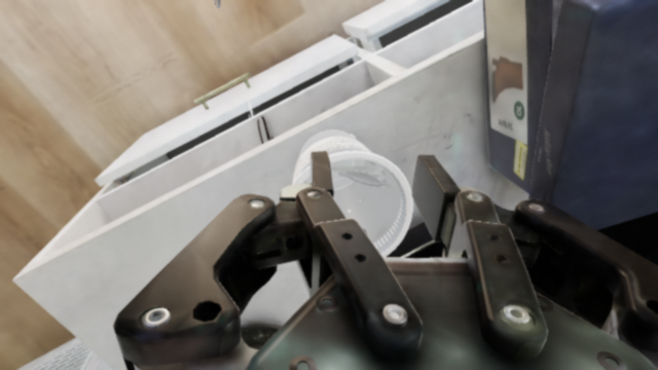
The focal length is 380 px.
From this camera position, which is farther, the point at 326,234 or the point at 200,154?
the point at 200,154

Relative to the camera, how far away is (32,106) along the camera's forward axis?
3.164ft

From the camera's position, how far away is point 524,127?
0.385m

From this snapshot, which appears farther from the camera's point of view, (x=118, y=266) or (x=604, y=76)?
(x=118, y=266)

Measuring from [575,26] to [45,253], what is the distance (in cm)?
64.5

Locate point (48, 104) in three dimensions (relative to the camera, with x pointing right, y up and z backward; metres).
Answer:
(-0.708, 0.204, -0.967)

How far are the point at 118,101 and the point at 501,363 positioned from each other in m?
1.105

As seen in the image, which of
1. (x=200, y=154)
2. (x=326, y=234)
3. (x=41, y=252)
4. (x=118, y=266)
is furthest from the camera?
(x=200, y=154)

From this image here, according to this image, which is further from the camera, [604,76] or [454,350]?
[604,76]

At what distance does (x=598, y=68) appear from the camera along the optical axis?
0.273 meters

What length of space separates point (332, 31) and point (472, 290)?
0.981m

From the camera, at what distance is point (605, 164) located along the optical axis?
1.142 feet

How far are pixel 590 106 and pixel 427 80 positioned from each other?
0.180 m

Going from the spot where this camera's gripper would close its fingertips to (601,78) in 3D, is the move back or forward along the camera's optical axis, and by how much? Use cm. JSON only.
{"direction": "forward", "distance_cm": 10.6}

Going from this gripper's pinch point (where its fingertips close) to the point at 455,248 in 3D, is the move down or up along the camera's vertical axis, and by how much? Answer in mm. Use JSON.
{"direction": "down", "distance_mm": 26}

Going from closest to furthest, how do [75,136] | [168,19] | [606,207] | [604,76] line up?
[604,76]
[606,207]
[168,19]
[75,136]

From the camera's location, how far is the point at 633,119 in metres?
0.314

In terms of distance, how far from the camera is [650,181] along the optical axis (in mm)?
378

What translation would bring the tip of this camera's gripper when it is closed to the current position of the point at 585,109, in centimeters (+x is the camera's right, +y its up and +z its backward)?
(18.1, 5.2, -12.4)

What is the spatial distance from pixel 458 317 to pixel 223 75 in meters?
1.005

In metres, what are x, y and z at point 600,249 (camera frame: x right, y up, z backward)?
(0.076, -0.018, -0.107)

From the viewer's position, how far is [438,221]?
0.469 ft

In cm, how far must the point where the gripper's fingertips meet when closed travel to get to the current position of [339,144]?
19.3

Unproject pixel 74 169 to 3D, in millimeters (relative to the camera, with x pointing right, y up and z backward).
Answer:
(-693, 43, -1042)

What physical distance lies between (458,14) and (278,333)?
64.9 cm

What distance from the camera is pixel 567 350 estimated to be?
0.079 meters

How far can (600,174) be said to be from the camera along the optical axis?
0.356 metres
